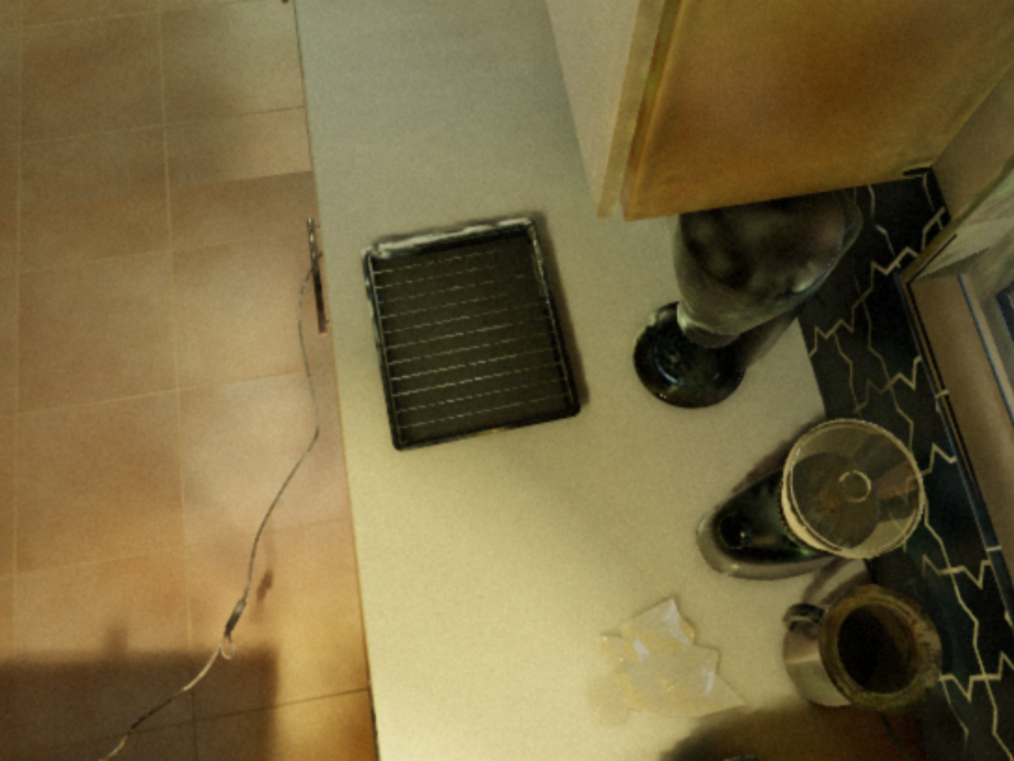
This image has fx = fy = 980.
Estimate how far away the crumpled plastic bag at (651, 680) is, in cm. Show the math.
Actual span ≈ 16.5 cm
Opposite edges: (592, 713), (711, 649)
Span in pixels = √((711 - 592)² + (713 - 649)²) = 135 px
Depth = focal length · actual span / span in pixels = 980 · 16.5 / 135 = 119.8 cm
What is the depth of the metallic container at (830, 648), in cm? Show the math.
Actual span ≈ 12.6 cm
Opposite edges: (861, 584), (861, 708)
Span in pixels = 708 - 584 = 124 px
Depth = focal length · actual span / span in pixels = 980 · 12.6 / 124 = 99.6 cm
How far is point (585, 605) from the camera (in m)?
1.229
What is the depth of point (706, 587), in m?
1.242
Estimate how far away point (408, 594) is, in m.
1.226
